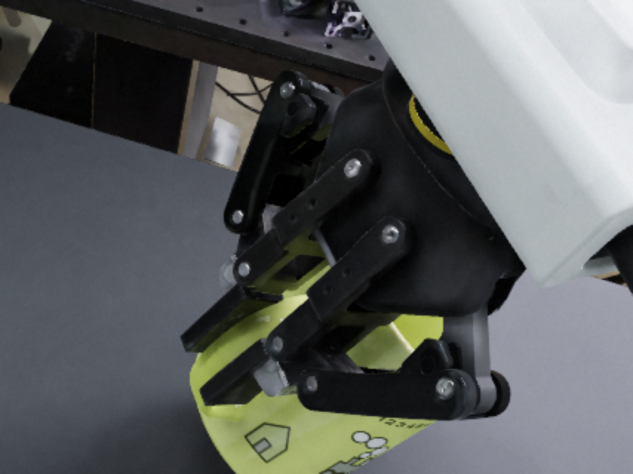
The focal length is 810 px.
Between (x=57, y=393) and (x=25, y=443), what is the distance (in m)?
0.029

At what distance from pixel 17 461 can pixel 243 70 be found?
29.8 centimetres

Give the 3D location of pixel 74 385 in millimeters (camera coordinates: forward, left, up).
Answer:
(404, 121, -75)

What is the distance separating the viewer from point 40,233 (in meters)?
0.451

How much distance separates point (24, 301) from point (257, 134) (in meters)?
0.207

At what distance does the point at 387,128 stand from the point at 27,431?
0.803 ft

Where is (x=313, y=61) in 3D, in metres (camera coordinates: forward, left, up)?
(0.544, 0.002, 0.119)

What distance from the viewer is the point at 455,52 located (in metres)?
0.133

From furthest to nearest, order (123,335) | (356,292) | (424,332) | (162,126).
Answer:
(162,126), (123,335), (424,332), (356,292)

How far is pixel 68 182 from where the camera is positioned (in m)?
0.476

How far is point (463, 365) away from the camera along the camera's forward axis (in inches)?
9.08

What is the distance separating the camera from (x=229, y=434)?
335 mm

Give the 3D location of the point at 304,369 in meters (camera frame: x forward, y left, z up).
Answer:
(0.265, 0.004, -0.043)

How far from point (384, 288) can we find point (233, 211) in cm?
7.0

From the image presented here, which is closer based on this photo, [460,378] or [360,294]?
[460,378]

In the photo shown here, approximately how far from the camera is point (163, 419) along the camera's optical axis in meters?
0.405

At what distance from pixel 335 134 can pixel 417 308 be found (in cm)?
6.4

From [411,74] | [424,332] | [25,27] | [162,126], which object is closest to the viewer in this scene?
[411,74]

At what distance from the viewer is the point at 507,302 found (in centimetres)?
50.2

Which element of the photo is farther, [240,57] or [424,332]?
[240,57]

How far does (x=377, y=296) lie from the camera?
0.246m

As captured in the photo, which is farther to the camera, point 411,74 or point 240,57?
point 240,57

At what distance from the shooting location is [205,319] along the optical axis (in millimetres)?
294
